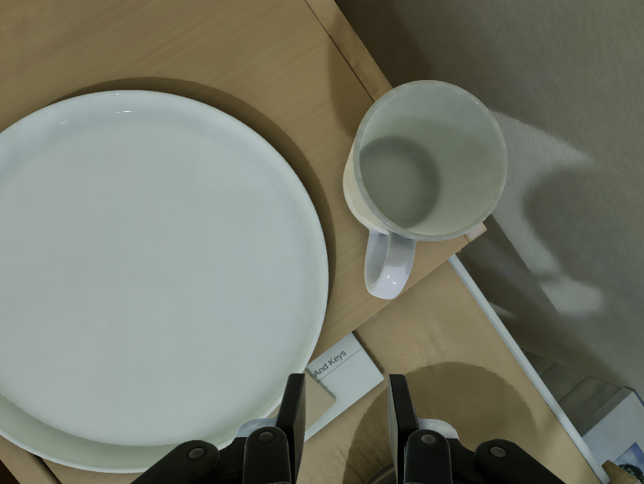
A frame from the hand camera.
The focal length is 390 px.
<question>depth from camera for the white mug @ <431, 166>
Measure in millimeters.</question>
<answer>306 mm.</answer>
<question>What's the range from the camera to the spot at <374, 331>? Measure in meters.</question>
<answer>0.350 m.</answer>
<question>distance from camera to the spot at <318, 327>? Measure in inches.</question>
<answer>11.4 in.</answer>
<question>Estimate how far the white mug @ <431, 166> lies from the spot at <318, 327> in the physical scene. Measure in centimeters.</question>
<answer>15.3 cm.</answer>
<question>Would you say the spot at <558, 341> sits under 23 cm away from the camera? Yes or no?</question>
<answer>No.</answer>
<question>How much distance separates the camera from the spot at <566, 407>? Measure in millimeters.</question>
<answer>512 mm.</answer>
